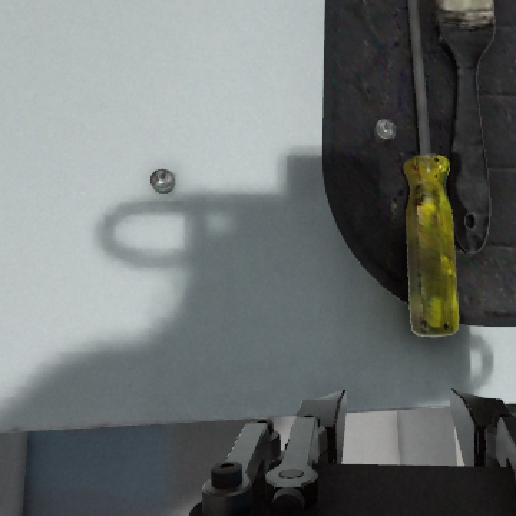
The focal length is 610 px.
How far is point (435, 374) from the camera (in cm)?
29.1
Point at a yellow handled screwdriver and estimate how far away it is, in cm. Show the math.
Position in the image: (423, 247)
Opposite edges: (404, 169), (449, 167)
Size in the image = sqrt((449 - 404)^2 + (169 - 167)^2) = 45 px
Physical size: about 2.2 cm
Distance = focal length * physical size / size in the image = 610 * 2.2 / 45 = 29.8 cm
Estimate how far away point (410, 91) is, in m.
0.318
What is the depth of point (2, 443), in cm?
37.9
